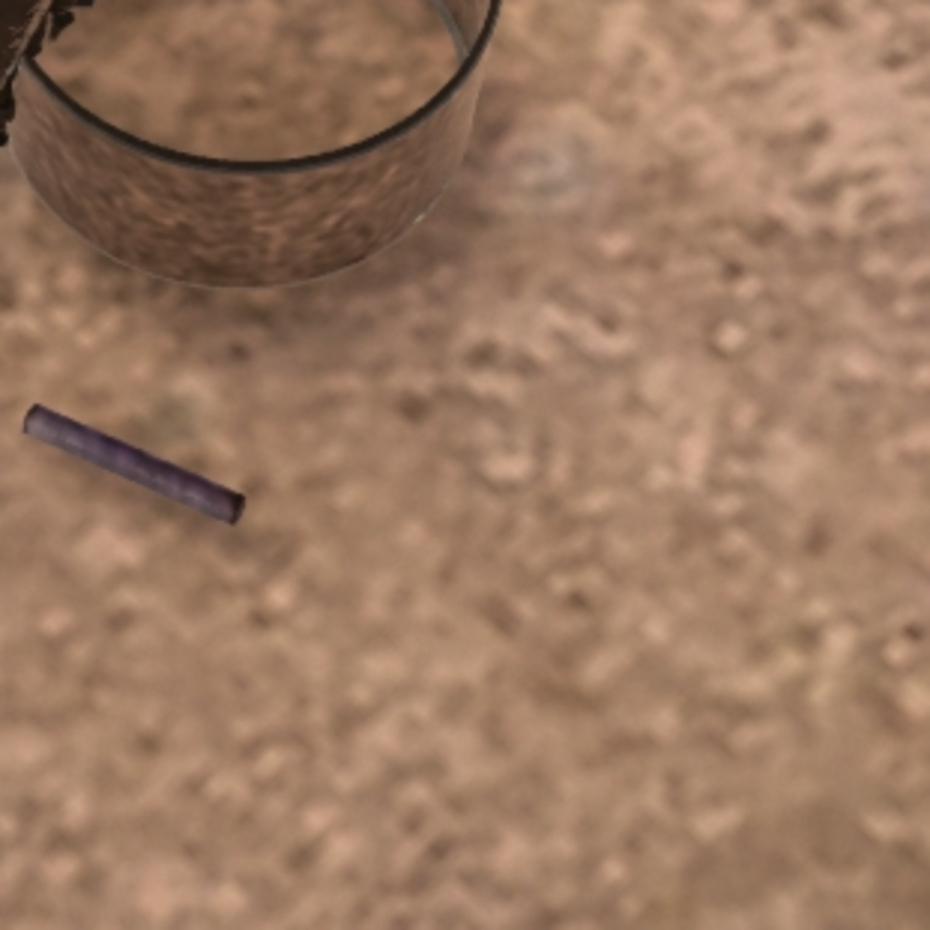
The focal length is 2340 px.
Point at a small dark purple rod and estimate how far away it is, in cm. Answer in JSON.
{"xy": [121, 453], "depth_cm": 26.7}
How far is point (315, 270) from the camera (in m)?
0.279
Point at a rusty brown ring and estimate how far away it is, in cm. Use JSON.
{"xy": [255, 222], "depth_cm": 26.6}
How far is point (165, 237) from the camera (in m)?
0.272
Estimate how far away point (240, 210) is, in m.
0.264
